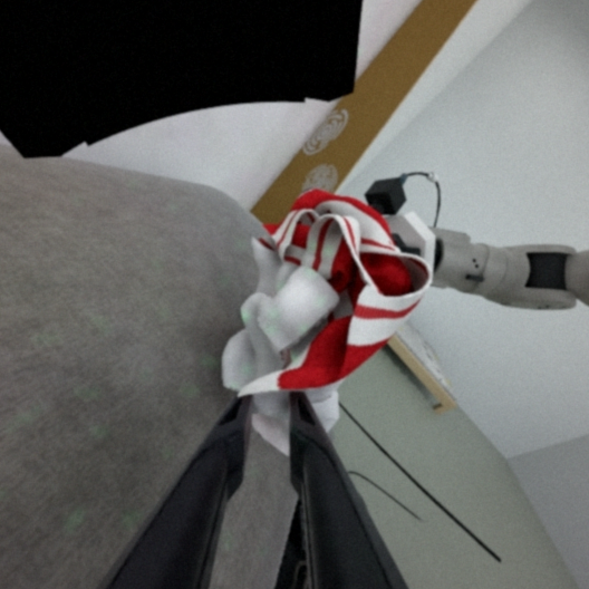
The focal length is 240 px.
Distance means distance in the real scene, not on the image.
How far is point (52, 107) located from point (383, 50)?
1.166 meters

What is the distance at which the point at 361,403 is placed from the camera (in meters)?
1.228

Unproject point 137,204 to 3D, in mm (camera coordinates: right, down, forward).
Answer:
(-193, -111, 282)

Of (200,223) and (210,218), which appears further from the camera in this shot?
(210,218)

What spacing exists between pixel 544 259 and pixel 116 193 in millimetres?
540

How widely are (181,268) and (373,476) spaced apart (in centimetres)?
106.4

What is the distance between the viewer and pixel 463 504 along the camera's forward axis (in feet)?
4.442

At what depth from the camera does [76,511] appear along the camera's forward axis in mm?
111

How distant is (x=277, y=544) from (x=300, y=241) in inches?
9.68

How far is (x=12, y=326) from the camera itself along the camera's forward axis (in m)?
0.129

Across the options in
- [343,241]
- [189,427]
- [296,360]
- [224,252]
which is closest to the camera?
[296,360]

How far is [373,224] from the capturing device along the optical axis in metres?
0.125

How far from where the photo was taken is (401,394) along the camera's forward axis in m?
1.703

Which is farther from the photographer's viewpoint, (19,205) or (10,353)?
(19,205)

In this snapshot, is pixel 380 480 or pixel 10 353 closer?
pixel 10 353

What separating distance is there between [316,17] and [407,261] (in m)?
0.110

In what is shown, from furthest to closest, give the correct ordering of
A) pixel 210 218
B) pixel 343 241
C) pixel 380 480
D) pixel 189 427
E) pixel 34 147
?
pixel 380 480
pixel 210 218
pixel 189 427
pixel 343 241
pixel 34 147

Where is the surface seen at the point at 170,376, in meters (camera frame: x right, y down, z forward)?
(-0.096, 0.062, 0.181)

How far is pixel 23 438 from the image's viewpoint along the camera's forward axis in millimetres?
110

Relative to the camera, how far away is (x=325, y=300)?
0.390 feet

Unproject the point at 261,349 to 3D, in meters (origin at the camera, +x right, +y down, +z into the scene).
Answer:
(-0.024, 0.037, 0.163)

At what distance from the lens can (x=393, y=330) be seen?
3.92 inches

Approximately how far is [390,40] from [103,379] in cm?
117.6
